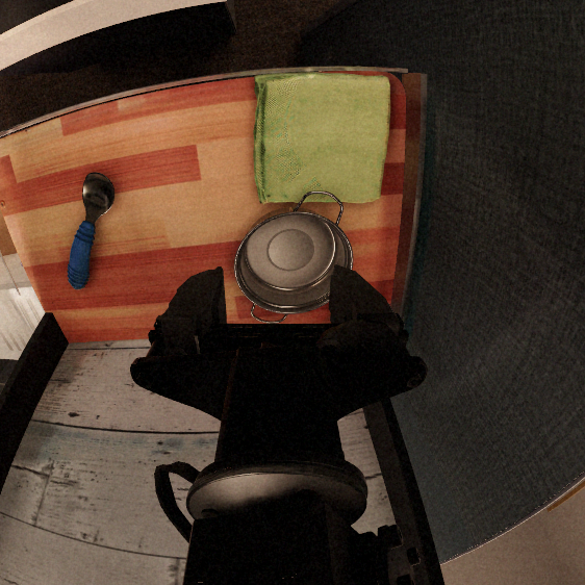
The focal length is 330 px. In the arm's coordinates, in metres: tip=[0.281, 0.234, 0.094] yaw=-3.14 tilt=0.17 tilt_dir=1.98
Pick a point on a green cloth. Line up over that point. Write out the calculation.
Green cloth: pixel (310, 150)
Spot straight below the gripper: (268, 200)
Offset right in the picture: about 0.032 m
Offset up in the picture: about 0.046 m
Picture right, in the arm's axes = (cos(yaw), sin(yaw)) = (cos(-3.14), sin(-3.14)) = (-1.000, -0.002)
Picture up, in the arm's axes = (-sin(yaw), cos(yaw)) = (0.002, -1.000)
Move = offset right * picture right + offset up * picture up = 0.032 * (-1.000, -0.002) + 0.046 * (0.002, -1.000) = (-0.032, -0.046) m
Target = tip + move = (0.281, 0.234) + (-0.032, -0.046) = (0.249, 0.188) m
Distance to move = sqrt((-0.032)^2 + (-0.046)^2) = 0.056 m
Lined up already (within 0.02 m)? 0.056 >= 0.02, so no
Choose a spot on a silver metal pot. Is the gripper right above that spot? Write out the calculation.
Silver metal pot: pixel (269, 260)
Spot straight below the gripper: (268, 200)
Offset right in the picture: about 0.000 m
Offset up in the picture: about -0.057 m
Picture right, in the arm's axes = (cos(yaw), sin(yaw)) = (cos(-3.14), sin(-3.14)) = (-1.000, -0.002)
Picture up, in the arm's axes = (-sin(yaw), cos(yaw)) = (0.002, -1.000)
Move = offset right * picture right + offset up * picture up = 0.000 * (-1.000, -0.002) + (-0.057) * (0.002, -1.000) = (0.000, 0.057) m
Target = tip + move = (0.281, 0.234) + (0.000, 0.057) = (0.281, 0.291) m
Distance to move = sqrt(0.000^2 + 0.057^2) = 0.057 m
Lined up (within 0.02 m)? 0.057 >= 0.02, so no
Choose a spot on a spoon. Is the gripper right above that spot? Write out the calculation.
Spoon: pixel (79, 273)
Spot straight below the gripper: (268, 200)
Offset right in the picture: about -0.184 m
Offset up in the picture: about -0.058 m
Picture right, in the arm's axes = (cos(yaw), sin(yaw)) = (cos(-3.14), sin(-3.14)) = (-1.000, -0.002)
Picture up, in the arm's axes = (-sin(yaw), cos(yaw)) = (0.002, -1.000)
Move = offset right * picture right + offset up * picture up = -0.184 * (-1.000, -0.002) + (-0.058) * (0.002, -1.000) = (0.184, 0.058) m
Target = tip + move = (0.281, 0.234) + (0.184, 0.058) = (0.465, 0.292) m
Distance to move = sqrt(0.184^2 + 0.058^2) = 0.193 m
Lined up (within 0.02 m)? 0.193 >= 0.02, so no
